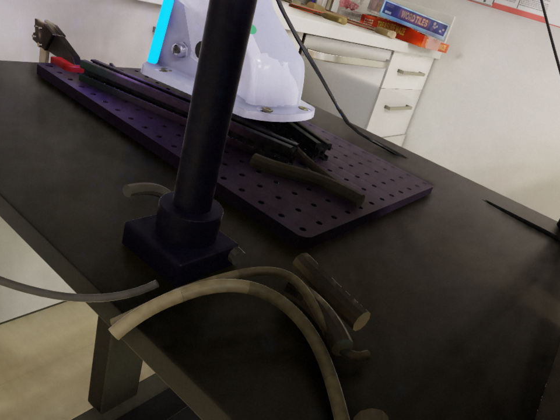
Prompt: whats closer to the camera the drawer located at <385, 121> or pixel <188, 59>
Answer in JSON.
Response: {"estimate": "pixel <188, 59>"}

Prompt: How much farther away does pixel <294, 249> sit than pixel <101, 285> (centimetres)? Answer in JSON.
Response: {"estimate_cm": 9.7}

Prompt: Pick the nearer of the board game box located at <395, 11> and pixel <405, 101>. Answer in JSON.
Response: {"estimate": "board game box located at <395, 11>"}

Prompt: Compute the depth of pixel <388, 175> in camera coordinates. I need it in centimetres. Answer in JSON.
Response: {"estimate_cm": 59.3}

